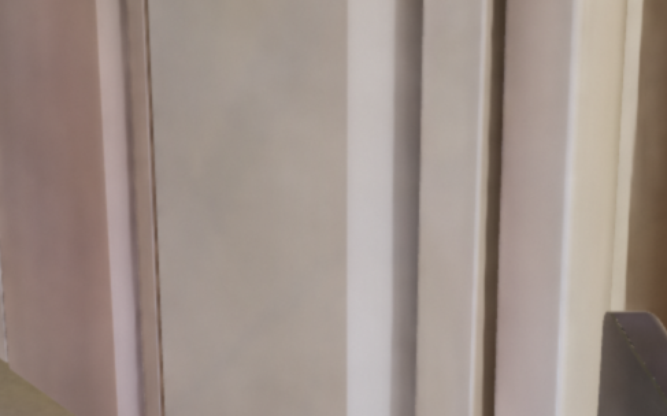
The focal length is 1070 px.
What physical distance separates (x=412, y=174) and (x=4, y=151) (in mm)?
243

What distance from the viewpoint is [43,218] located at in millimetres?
455

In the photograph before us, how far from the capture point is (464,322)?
0.277 m

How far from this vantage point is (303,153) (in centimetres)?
31.4

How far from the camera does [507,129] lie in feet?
0.833

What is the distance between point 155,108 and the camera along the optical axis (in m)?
0.371

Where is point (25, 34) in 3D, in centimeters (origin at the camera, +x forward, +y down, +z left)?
(43.7, -7.1, 12.6)

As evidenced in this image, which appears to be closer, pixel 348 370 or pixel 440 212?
pixel 440 212

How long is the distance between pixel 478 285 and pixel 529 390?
0.029 meters

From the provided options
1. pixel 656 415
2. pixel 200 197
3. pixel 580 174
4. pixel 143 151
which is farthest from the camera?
pixel 143 151

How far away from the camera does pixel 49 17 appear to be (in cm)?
41.8

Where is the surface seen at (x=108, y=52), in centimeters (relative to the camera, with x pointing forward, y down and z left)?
(39.4, -5.7, 8.3)

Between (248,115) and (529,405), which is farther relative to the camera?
(248,115)

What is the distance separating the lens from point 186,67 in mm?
351

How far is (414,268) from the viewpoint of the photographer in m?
0.303

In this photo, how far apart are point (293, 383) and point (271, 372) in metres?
0.011

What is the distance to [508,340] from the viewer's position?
267 mm

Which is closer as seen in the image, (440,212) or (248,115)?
(440,212)

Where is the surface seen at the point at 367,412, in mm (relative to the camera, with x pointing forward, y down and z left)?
(319, 60, -10)

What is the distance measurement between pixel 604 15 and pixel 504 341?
0.084 metres

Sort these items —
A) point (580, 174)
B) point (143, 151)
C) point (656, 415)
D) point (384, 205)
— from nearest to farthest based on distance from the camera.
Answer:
point (656, 415), point (580, 174), point (384, 205), point (143, 151)

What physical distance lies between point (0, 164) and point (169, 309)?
13.7cm

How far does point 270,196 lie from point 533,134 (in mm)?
106
